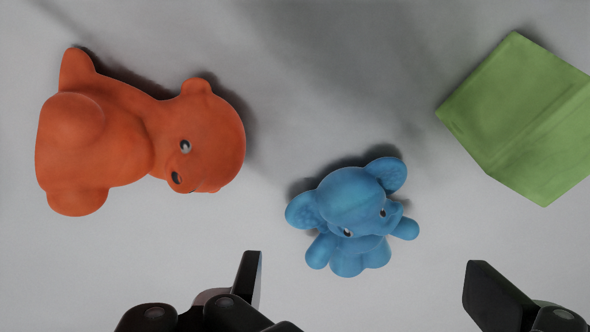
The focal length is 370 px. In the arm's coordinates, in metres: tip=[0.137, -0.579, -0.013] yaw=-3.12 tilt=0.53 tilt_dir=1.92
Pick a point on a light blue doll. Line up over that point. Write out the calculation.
Light blue doll: at (360, 240)
Where the gripper would land: (321, 162)
Error right in the picture ~ 0.022 m
Error up in the picture ~ -0.042 m
Picture right, in the arm's axes = (cos(yaw), sin(yaw)) = (cos(-3.12), sin(-3.12)) = (-1.000, -0.022)
Picture up, in the arm's axes = (-sin(yaw), cos(yaw)) = (0.022, -1.000)
Move = error right * picture right + error up * picture up = 0.022 * (-1.000, -0.022) + (-0.042) * (0.022, -1.000) = (-0.023, 0.042) m
Target = tip + move = (0.137, -0.579) + (-0.023, 0.042) = (0.114, -0.537) m
Distance to move = sqrt((-0.023)**2 + 0.042**2) = 0.048 m
Lined up before moving (within 0.02 m)? 0.048 >= 0.02, so no
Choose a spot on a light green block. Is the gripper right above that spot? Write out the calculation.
Light green block: at (499, 112)
Where the gripper would land: (321, 162)
Error right in the picture ~ 0.073 m
Error up in the picture ~ 0.049 m
Picture right, in the arm's axes = (cos(yaw), sin(yaw)) = (cos(-3.12), sin(-3.12)) = (-1.000, -0.022)
Picture up, in the arm's axes = (-sin(yaw), cos(yaw)) = (0.022, -1.000)
Move = error right * picture right + error up * picture up = 0.073 * (-1.000, -0.022) + 0.049 * (0.022, -1.000) = (-0.072, -0.051) m
Target = tip + move = (0.137, -0.579) + (-0.072, -0.051) = (0.065, -0.630) m
Distance to move = sqrt((-0.072)**2 + (-0.051)**2) = 0.088 m
Lined up (within 0.02 m)? 0.088 >= 0.02, so no
